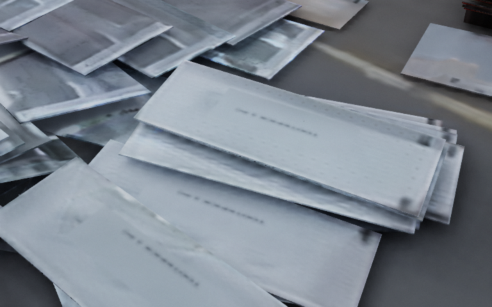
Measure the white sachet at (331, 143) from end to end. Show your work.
True size ≈ 9.3 cm
Edges: (162, 84), (432, 179)
Size in the image = √((432 − 162)² + (179 − 84)²) = 286 px
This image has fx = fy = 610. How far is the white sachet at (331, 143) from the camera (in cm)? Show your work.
Depth = focal length × true size / size in the image = 610 × 9.3 / 286 = 19.8 cm
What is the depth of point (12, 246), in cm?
16.7
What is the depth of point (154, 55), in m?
0.247
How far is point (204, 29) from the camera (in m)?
0.266
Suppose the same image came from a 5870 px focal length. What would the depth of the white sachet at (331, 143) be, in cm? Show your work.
Depth = focal length × true size / size in the image = 5870 × 9.3 / 286 = 190.9 cm
